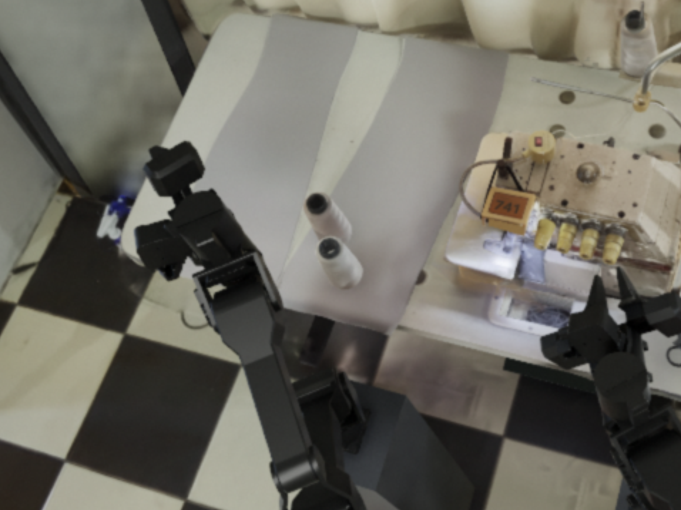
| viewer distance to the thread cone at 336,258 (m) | 1.40 |
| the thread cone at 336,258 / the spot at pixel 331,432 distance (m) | 0.30 |
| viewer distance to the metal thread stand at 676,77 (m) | 1.35 |
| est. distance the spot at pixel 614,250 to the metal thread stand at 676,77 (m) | 0.32 |
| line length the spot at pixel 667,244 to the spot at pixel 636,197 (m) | 0.09 |
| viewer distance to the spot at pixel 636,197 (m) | 1.21 |
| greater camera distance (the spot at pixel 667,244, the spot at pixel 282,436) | spot at pixel 667,244 |
